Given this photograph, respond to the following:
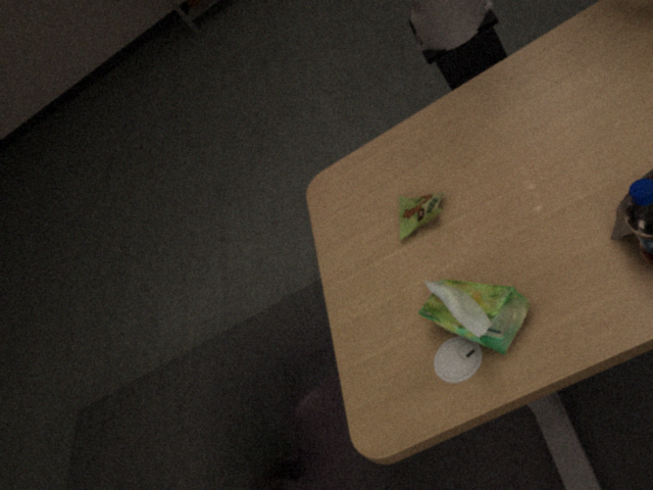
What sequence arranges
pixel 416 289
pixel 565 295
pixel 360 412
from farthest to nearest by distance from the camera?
pixel 416 289 → pixel 360 412 → pixel 565 295

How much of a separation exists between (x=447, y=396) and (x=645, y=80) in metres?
0.62

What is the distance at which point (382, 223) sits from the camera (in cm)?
122.1

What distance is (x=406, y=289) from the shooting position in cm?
109.1

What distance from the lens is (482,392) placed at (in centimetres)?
90.3

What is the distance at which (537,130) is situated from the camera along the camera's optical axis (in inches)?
44.76

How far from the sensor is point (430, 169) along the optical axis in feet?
4.04

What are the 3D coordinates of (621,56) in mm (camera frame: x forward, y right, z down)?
(1126, 515, -328)

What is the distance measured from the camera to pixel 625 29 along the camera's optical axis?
116.0 cm

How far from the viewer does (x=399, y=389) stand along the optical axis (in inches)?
38.67

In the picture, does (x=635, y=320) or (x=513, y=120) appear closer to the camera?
(x=635, y=320)

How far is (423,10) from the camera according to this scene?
137.0 cm

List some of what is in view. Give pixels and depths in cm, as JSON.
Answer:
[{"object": "green tissue pack", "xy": [506, 299], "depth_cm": 88.5}, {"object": "small green snack bag", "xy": [412, 215], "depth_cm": 115.0}]

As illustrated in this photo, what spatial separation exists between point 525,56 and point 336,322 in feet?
2.11

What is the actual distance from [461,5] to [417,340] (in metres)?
0.76

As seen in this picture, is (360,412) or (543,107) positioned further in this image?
(543,107)

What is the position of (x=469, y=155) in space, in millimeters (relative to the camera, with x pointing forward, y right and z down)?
(1194, 265, -165)

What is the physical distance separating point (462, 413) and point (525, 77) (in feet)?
2.22
